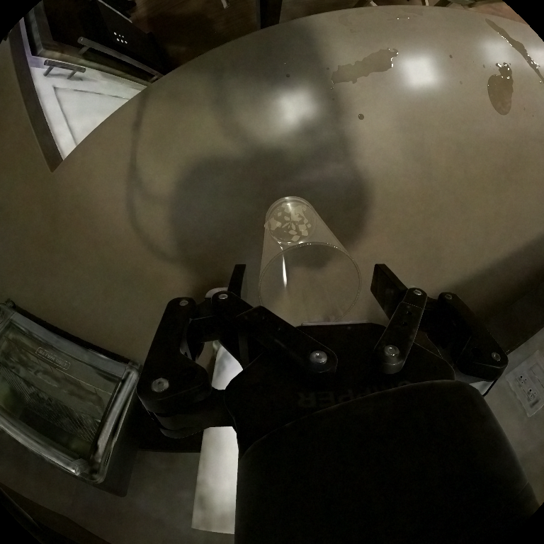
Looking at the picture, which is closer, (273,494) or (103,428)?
(273,494)

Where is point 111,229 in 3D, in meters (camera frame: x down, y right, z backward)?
(-0.061, -0.233, -0.301)

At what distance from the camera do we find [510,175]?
25.5 centimetres

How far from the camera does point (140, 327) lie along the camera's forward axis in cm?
39.4

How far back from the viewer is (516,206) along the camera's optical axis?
11.08 inches

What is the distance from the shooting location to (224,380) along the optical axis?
11.81 inches

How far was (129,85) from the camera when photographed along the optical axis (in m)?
0.58

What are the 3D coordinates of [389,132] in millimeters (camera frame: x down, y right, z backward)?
(-173, 145, -245)

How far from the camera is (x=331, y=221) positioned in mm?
305

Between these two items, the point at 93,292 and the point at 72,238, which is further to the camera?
the point at 93,292

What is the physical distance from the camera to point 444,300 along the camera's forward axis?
10.5cm

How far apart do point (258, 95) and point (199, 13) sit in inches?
47.53

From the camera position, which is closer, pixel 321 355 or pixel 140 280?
pixel 321 355

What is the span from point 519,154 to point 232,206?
498 millimetres

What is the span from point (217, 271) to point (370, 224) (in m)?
0.22

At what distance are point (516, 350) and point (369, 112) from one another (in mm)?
567

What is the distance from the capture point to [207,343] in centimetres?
41.2

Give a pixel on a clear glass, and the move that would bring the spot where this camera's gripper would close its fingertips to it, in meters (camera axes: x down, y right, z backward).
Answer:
(314, 293), offset (0.023, 0.012, -0.050)
